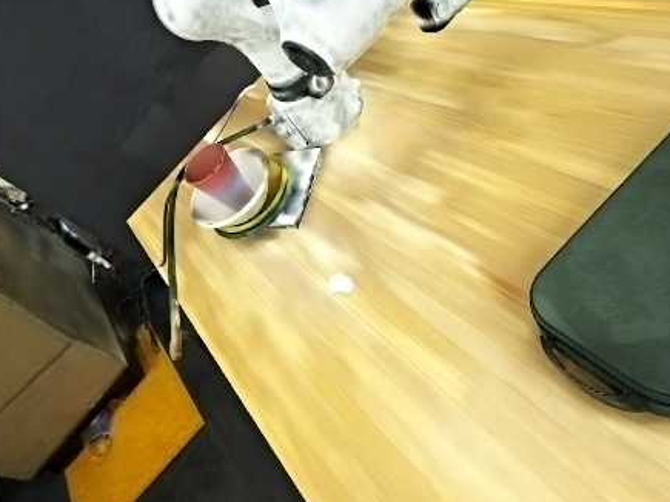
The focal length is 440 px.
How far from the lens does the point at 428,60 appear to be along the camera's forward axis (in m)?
0.823

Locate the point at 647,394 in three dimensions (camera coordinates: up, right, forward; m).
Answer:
(-0.116, 0.252, 0.414)

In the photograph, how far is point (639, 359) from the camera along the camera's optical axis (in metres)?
0.417

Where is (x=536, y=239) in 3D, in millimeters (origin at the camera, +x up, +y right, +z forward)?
(18, 239, 580)

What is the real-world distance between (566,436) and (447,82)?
0.556 m

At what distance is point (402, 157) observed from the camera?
738 mm

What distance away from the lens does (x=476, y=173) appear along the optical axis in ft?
2.175

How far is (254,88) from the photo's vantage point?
1.058m

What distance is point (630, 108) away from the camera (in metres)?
0.611

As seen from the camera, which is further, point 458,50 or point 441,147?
point 458,50

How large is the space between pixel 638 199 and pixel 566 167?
14.2 centimetres

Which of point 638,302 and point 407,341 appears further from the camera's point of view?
point 407,341

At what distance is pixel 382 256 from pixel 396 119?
271mm

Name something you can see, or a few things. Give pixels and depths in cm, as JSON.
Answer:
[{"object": "cup", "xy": [222, 182], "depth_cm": 70.7}]

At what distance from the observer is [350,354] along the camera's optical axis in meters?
0.611

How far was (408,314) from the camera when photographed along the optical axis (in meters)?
0.603

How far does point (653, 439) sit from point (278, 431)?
395 mm

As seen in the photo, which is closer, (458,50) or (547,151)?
(547,151)
